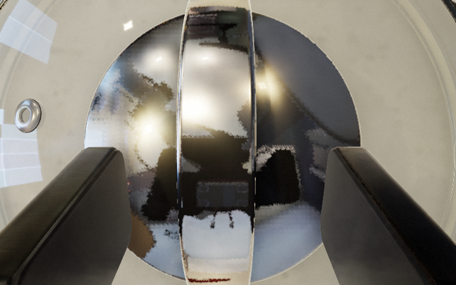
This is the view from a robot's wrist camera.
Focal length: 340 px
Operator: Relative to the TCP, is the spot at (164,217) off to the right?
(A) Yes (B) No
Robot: (B)
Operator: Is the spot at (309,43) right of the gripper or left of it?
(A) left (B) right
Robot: (B)
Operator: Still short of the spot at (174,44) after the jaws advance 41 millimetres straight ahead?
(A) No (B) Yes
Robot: (A)
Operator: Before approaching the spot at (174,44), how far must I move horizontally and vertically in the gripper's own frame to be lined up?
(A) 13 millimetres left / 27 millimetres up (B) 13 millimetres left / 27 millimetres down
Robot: (A)
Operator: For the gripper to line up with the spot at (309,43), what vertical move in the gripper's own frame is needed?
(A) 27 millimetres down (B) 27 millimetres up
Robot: (B)
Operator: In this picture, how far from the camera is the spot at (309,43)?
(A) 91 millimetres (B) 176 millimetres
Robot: (A)
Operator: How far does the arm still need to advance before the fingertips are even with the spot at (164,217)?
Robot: 8 millimetres.
